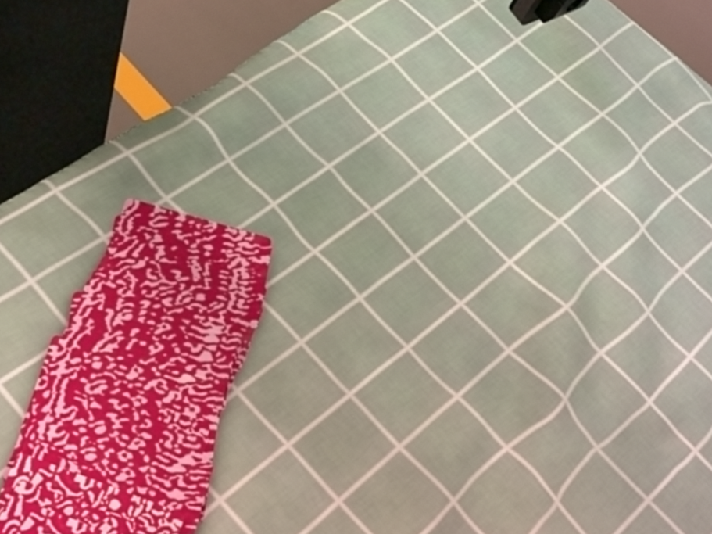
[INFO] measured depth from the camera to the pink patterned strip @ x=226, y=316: 23.4 in
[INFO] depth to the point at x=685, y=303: 27.6 in
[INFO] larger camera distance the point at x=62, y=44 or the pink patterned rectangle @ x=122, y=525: the point at x=62, y=44
